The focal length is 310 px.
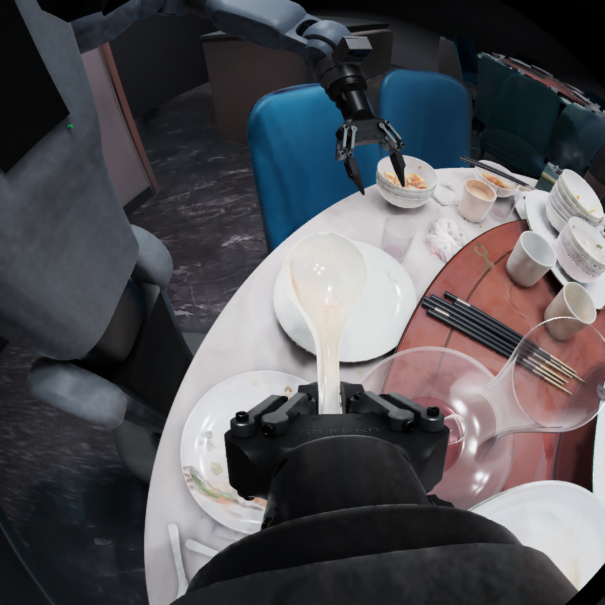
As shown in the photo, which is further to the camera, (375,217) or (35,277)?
(375,217)

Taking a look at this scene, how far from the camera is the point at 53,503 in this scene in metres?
0.834

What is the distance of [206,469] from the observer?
0.328 metres

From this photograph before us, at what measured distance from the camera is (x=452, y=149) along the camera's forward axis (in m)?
1.086

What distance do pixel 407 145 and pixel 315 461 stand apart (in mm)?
1376

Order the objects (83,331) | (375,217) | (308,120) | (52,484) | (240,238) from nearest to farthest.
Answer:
(83,331), (375,217), (308,120), (52,484), (240,238)

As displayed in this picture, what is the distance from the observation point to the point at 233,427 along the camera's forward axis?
0.362ft

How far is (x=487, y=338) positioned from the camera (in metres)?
0.364

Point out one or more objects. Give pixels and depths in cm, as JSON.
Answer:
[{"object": "white ladle", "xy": [322, 275], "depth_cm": 28.6}, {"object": "chair", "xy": [517, 155], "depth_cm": 135.7}, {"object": "cup", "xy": [478, 192], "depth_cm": 54.3}, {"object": "stacked bowl", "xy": [579, 195], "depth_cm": 43.1}]

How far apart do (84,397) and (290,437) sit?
0.941 feet

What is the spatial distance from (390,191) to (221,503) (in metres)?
0.562

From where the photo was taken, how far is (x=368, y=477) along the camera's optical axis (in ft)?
0.204

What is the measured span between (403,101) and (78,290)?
1.257 meters

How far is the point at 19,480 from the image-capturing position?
33.75 inches

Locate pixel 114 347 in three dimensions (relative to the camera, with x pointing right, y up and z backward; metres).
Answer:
(-0.227, -0.055, -0.319)

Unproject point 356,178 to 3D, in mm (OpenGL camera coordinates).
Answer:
(83, 191, -439)

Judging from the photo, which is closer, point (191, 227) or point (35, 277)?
point (35, 277)

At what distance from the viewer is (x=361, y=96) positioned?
411 mm
